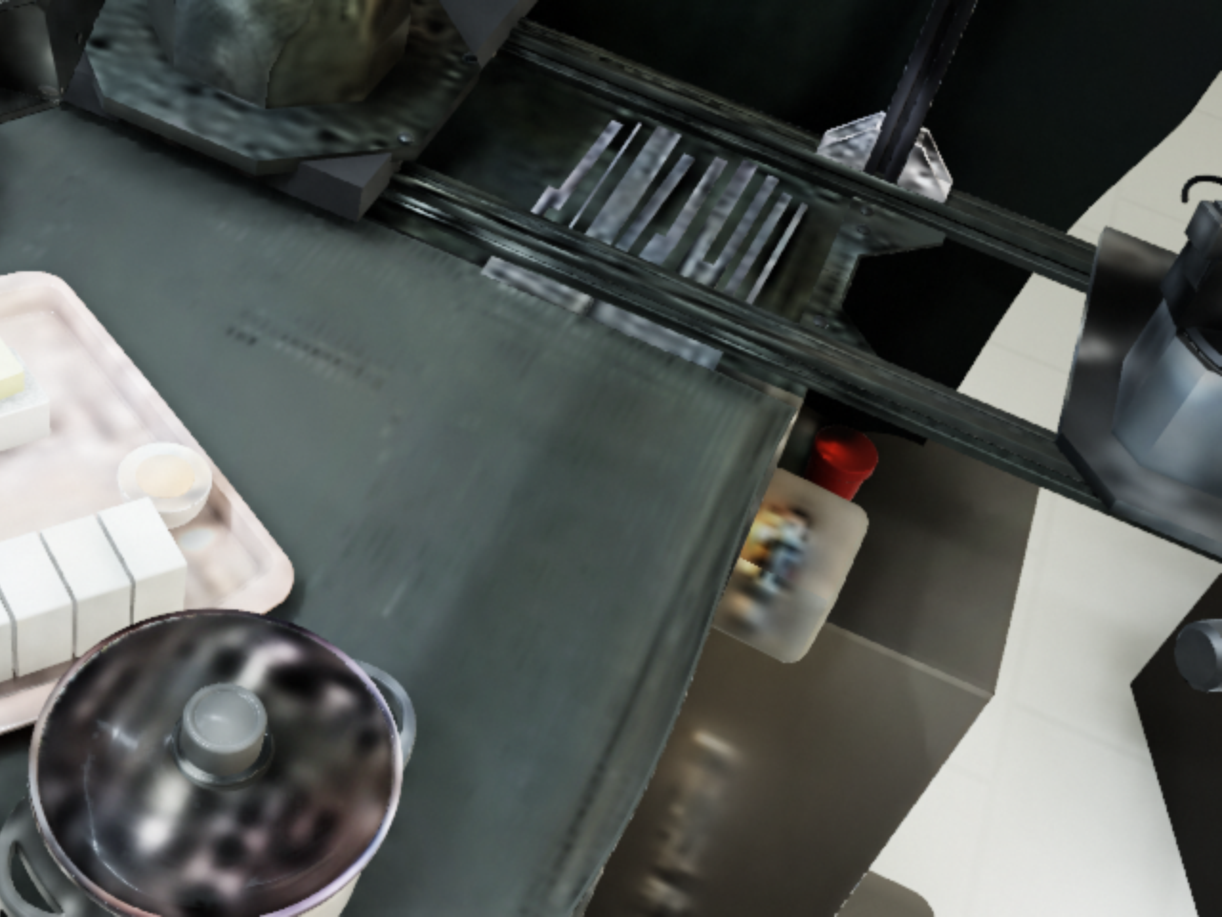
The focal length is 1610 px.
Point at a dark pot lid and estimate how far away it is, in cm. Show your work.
Pixel: (251, 747)
Endpoints: (29, 762), (402, 762)
Apparent span = 402 - 29 = 373 px
Physical span ≈ 12.0 cm
Distance from the camera = focal length * physical span / apparent span = 1610 * 12.0 / 373 = 51.8 cm
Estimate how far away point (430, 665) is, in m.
0.64
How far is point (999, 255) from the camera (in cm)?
90.9
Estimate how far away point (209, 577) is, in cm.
65.0
